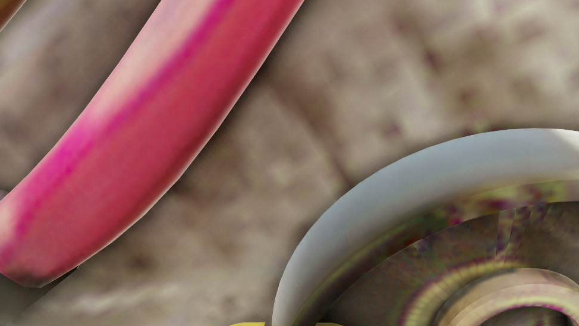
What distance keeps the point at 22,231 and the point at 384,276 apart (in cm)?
5.7

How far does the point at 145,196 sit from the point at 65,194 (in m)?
0.010

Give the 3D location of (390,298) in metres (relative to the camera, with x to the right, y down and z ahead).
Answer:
(0.018, 0.024, 0.088)

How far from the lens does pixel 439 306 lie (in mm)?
89

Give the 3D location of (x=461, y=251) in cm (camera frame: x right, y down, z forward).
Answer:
(2.9, 1.5, 8.4)

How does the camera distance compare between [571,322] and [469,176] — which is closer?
[469,176]

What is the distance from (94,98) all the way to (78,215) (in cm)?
1.6

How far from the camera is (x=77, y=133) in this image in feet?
0.215

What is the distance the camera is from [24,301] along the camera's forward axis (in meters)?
0.086

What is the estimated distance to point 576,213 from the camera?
80 millimetres

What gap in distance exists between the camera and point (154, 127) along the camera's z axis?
0.205 ft

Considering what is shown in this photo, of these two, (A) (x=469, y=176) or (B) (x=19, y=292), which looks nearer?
(A) (x=469, y=176)

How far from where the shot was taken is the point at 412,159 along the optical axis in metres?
0.075

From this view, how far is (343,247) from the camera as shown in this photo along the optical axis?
68 mm

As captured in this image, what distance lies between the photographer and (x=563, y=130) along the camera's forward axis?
74 mm

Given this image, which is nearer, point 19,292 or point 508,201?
point 508,201

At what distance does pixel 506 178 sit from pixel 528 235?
2.6 centimetres

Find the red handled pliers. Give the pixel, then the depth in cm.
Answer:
(157, 116), 6.2 cm
